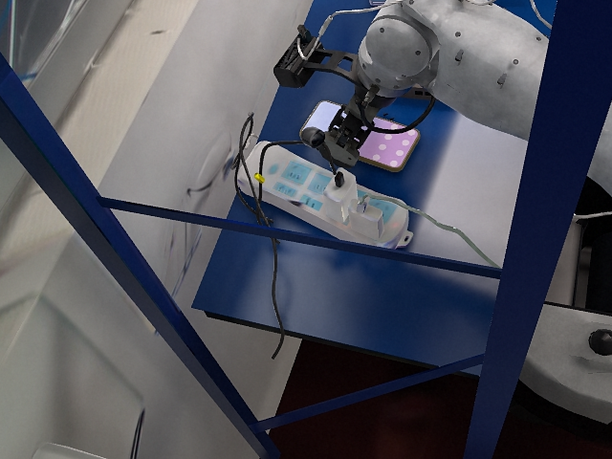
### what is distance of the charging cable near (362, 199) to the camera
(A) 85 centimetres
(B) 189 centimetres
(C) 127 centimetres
A

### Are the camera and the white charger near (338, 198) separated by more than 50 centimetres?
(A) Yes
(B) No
A

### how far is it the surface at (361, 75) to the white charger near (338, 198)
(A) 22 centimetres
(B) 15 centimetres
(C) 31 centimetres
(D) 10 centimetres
B

